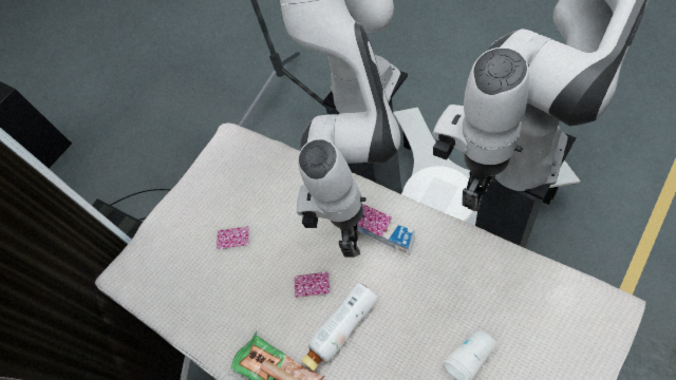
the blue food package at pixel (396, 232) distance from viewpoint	1.3 m
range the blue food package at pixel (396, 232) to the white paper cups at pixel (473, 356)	0.3 m
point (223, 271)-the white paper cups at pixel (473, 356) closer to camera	the white paper cups at pixel (473, 356)
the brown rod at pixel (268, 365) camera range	1.1 m
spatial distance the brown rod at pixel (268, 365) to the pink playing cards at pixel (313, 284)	0.2 m
